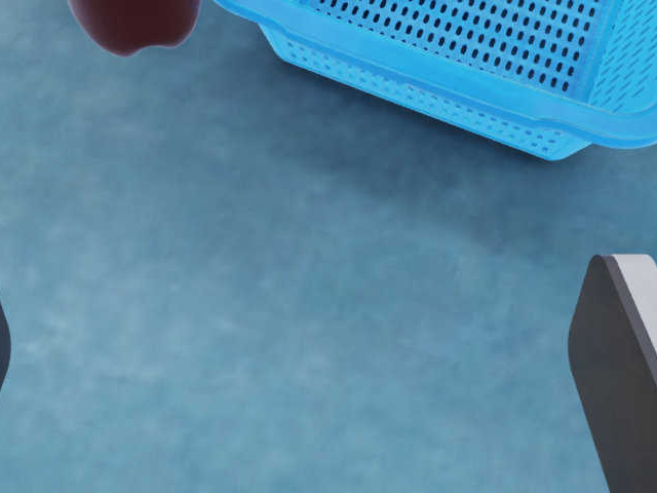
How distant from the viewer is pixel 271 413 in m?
0.452

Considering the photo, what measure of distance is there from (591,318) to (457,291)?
1.198ft

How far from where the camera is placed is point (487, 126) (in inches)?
20.18

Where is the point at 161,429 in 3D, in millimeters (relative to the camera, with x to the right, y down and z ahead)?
(-91, 100, 448)

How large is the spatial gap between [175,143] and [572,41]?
262 mm

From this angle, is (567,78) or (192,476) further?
(567,78)

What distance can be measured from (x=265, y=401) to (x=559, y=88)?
26.7cm

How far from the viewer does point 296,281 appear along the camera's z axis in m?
0.479

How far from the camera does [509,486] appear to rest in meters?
0.443

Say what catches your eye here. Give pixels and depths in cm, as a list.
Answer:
- blue basket [647, 68]: 44.8 cm

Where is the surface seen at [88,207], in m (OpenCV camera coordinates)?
(-0.144, -0.023, 0.491)

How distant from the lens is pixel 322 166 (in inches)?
19.87

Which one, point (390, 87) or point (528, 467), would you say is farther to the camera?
point (390, 87)

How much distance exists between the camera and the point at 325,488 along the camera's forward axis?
0.440m

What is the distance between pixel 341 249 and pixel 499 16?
0.625ft

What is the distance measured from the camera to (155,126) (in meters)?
0.511

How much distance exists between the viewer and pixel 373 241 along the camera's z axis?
489mm
